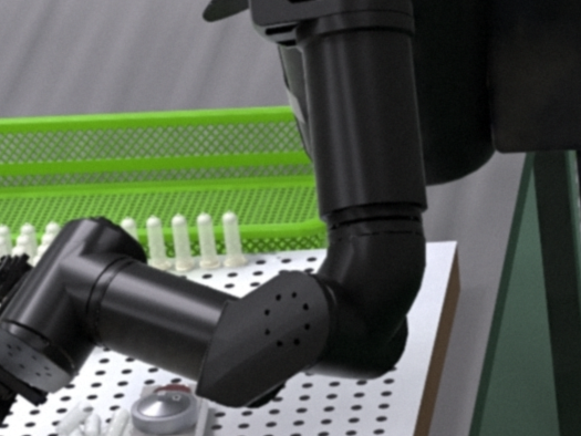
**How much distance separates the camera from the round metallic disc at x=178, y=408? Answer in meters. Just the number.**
3.8

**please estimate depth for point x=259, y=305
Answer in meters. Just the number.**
3.3

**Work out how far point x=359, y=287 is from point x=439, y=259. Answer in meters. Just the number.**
0.8

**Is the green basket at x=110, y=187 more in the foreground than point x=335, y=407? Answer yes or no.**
no

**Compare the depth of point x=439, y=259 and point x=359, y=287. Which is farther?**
point x=439, y=259

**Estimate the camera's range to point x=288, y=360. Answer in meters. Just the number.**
3.3

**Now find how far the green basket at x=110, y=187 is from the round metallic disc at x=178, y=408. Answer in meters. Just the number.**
0.7

